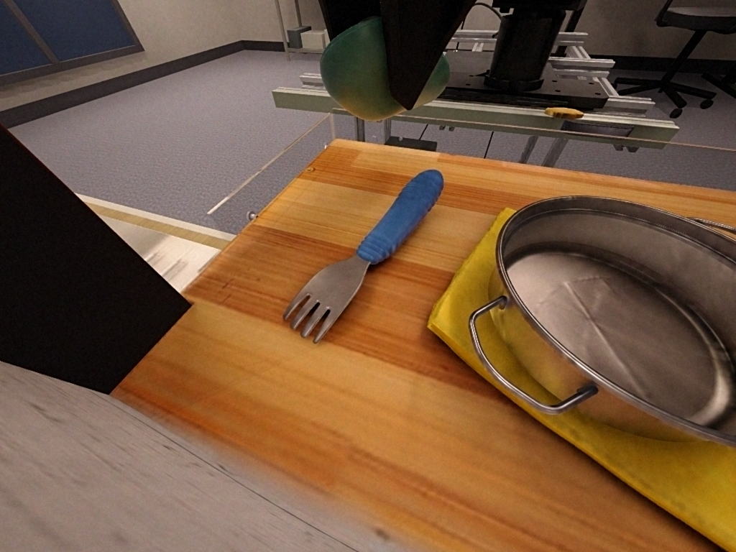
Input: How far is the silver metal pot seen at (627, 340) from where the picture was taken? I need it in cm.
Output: 10.3
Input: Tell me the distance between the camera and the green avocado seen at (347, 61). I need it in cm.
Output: 10.7
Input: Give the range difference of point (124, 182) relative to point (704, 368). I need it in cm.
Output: 126.3
